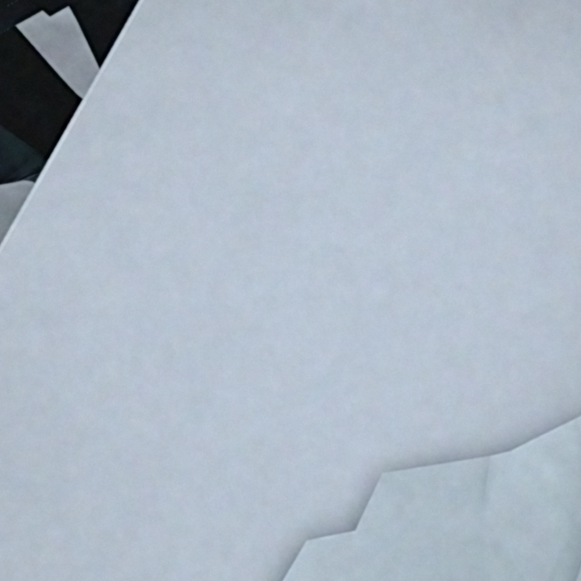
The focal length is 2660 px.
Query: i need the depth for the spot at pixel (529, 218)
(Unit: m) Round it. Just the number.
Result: 0.34
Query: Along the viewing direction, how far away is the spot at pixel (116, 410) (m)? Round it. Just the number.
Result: 0.33
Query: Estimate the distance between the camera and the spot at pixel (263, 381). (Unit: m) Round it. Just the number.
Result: 0.33
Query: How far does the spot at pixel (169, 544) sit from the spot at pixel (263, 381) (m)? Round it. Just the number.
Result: 0.03
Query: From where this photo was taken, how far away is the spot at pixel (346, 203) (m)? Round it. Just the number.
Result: 0.35
